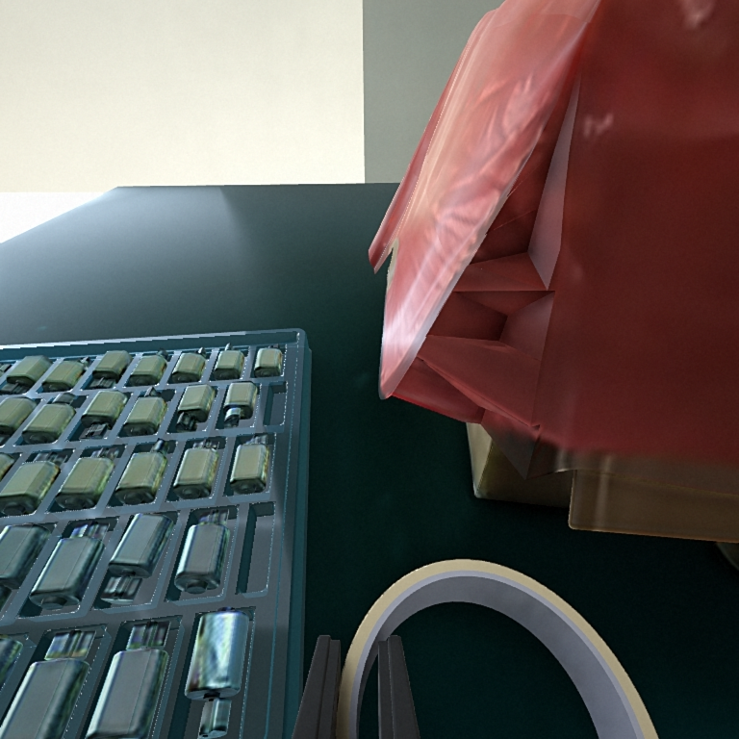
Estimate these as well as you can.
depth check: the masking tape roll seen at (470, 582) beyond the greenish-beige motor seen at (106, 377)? no
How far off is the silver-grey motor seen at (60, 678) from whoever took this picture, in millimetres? Somewhere near 138 millimetres.
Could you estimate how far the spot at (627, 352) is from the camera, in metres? Close to 0.103 metres.
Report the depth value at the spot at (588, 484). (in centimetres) Its depth is about 11.7 centimetres.
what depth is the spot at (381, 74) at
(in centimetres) Estimated at 110.0 centimetres.
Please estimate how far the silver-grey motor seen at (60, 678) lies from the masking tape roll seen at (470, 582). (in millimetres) Straight line: 156 millimetres.
